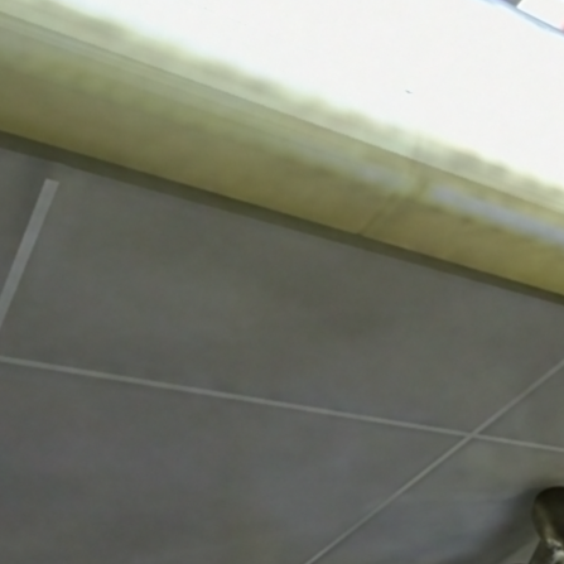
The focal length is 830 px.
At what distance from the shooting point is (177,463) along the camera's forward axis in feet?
0.619

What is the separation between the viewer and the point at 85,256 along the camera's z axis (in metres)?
0.131

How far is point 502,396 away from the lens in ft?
0.580

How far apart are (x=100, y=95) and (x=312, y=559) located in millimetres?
175

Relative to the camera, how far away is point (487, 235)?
0.450 ft

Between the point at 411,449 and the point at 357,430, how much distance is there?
18mm

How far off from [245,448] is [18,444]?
0.046m

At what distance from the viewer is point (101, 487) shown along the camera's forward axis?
19.5cm

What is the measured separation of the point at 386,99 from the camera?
127mm

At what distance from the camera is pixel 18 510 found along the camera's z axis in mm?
200

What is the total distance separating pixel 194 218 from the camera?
12.6 cm

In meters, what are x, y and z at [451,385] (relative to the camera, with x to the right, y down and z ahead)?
(0.036, 0.022, 0.171)

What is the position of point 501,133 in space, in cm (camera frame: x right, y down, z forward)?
(3.8, -2.5, 13.8)

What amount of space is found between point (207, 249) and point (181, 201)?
0.011 m

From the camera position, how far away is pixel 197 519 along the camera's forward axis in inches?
8.44

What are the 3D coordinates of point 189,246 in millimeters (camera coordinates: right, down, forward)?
(-14, -5, 131)

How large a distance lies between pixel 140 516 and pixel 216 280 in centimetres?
9.6

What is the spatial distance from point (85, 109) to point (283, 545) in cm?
15.9
